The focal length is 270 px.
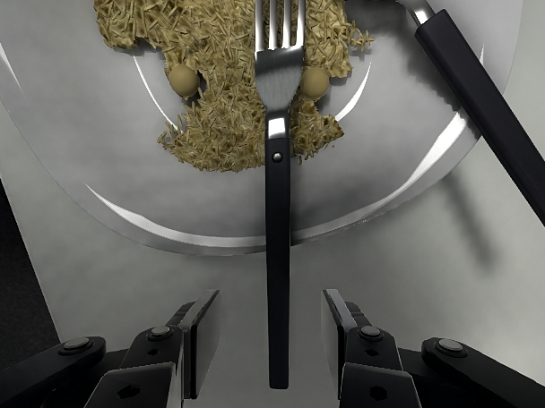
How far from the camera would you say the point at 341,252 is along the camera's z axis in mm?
168

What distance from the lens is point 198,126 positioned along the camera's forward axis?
0.142 meters

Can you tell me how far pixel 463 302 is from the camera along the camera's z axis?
17.3 centimetres

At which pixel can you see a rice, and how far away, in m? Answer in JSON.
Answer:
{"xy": [197, 133], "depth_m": 0.142}

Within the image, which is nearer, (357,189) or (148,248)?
(357,189)

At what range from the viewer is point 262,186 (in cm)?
14.0

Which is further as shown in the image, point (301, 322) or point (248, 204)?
point (301, 322)

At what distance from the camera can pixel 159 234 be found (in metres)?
0.127

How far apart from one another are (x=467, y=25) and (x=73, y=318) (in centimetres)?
27.2

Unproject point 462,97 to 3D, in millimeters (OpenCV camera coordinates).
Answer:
(76, -42, 105)

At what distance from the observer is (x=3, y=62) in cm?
11.2

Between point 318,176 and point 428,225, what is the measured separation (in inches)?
3.21

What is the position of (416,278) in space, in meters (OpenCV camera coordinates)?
(0.093, 0.048, 0.170)

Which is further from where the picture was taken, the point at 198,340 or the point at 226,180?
the point at 226,180

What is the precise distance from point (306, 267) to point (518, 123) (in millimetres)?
124

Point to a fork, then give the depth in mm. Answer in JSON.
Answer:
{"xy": [277, 89], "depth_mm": 121}

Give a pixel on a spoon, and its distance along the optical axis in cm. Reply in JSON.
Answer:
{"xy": [529, 173], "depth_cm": 10.0}

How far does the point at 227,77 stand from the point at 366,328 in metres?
0.126

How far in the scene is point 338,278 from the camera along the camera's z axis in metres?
0.172

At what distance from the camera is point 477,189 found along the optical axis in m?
0.156
